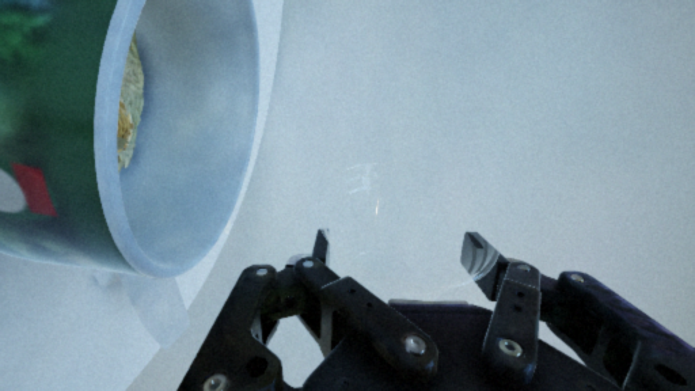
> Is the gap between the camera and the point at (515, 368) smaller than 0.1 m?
Yes.
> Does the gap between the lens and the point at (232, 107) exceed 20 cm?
No.
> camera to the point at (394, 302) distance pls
Around 9.6 cm.
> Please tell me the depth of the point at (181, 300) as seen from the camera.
Around 20.2 cm.
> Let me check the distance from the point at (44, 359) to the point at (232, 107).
Around 18.3 cm.
